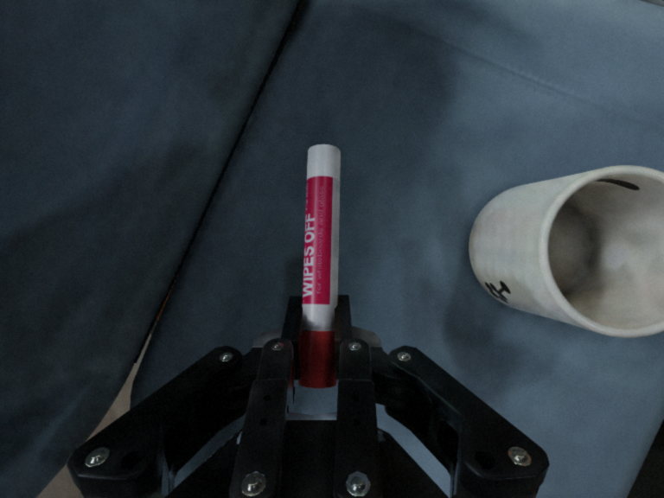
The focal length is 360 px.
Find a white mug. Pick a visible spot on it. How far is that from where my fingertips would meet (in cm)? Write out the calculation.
Where the fingertips would meet: pixel (319, 312), depth ~ 18.8 cm
White mug: pixel (565, 243), depth ~ 27.8 cm
Ahead = object depth - fingertip depth = 27.8 - 18.8 = 9.0 cm
Right of the fingertips ~ 18.6 cm
Down from the fingertips ~ -3.7 cm
Distance = sqrt(ahead**2 + right**2 + down**2) = sqrt(9.0**2 + 18.6**2 + (-3.7)**2) = 21.0 cm
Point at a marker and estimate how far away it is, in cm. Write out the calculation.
Pixel: (322, 188)
Edge pixels: (318, 331), (325, 144)
Apparent size = sqrt((325 - 318)**2 + (331 - 144)**2) = 187 px
Actual size ~ 9.0 cm
Distance from the camera = focal length * actual size / apparent size = 360 * 9.0 / 187 = 17.3 cm
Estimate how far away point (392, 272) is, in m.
0.29
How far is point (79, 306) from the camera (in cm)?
21.5
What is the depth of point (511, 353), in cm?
28.5
